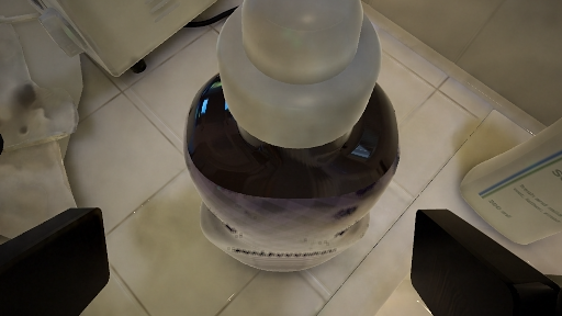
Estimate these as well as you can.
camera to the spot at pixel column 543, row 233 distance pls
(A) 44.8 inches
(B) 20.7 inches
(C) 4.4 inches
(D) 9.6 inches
(D)
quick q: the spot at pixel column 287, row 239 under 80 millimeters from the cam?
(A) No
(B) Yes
(A)
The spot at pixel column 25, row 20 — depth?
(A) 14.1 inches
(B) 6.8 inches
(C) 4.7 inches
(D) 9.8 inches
(A)
